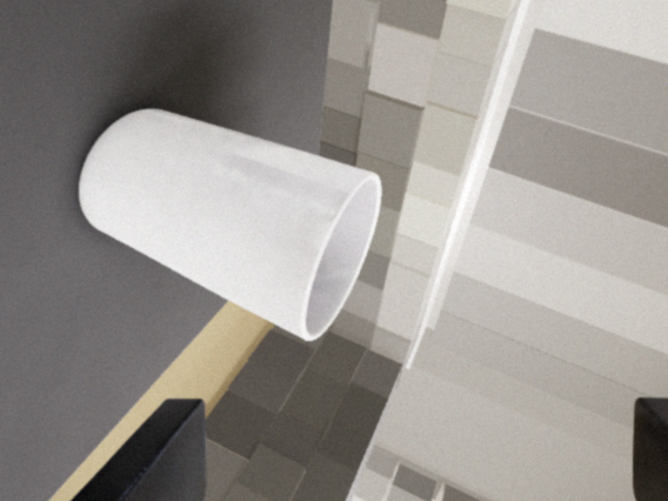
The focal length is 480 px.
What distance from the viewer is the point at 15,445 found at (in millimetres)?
284

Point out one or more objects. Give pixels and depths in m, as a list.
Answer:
- white mug (315, 213): 0.199 m

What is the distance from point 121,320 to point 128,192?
0.117m

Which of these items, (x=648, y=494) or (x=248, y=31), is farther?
(x=248, y=31)

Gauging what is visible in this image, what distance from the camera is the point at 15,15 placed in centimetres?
17.9

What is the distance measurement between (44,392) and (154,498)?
0.234 metres

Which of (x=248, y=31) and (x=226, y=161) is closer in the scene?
(x=226, y=161)

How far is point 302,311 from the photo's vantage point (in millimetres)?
205

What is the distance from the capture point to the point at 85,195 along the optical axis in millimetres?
238

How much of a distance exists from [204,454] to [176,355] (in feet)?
1.013

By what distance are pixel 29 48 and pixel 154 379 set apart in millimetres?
255

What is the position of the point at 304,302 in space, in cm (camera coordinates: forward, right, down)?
(20.3, -1.0, 1.9)

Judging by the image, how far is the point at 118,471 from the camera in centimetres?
8.2

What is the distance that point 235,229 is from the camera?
20.7 centimetres

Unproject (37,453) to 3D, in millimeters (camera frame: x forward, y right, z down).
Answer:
(302, -155, 103)

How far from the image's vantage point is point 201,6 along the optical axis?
0.256 meters

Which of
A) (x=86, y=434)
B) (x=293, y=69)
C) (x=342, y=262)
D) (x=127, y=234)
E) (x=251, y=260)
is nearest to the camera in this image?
(x=251, y=260)

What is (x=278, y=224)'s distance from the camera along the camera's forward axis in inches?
7.92
